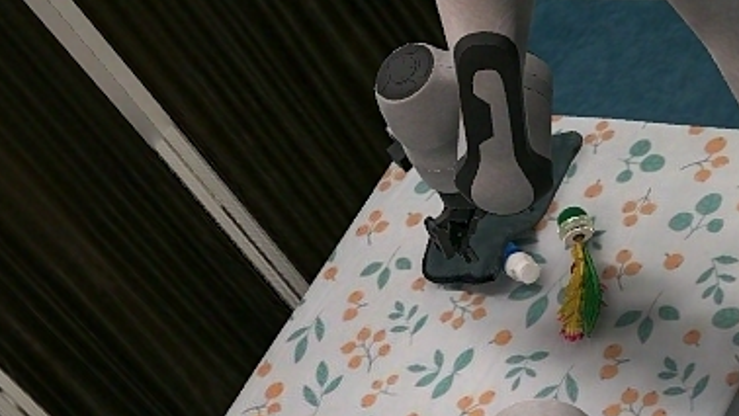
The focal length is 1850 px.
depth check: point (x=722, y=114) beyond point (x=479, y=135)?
Yes.
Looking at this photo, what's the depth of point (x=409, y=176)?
2.50m.
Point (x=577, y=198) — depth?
2.29m.
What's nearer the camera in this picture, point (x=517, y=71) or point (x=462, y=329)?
Point (x=517, y=71).
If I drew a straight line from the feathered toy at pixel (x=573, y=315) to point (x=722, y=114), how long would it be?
0.34m.
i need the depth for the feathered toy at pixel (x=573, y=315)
2.12m.
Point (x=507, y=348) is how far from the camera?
2.18m.
